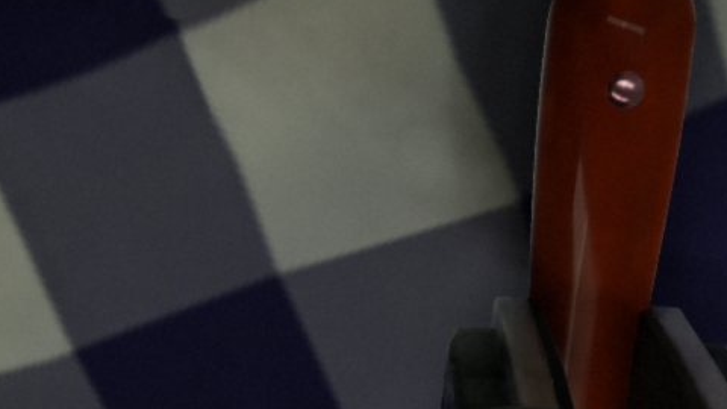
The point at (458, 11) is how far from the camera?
Close to 18.1 centimetres.
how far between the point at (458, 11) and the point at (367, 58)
About 1.7 centimetres, straight-line.
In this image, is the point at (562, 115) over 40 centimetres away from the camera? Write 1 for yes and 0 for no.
0
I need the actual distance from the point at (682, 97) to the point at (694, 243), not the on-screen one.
Approximately 5.0 centimetres.
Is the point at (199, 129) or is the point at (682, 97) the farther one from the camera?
The point at (199, 129) lies farther out.
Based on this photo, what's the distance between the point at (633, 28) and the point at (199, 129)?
About 7.6 centimetres, straight-line.
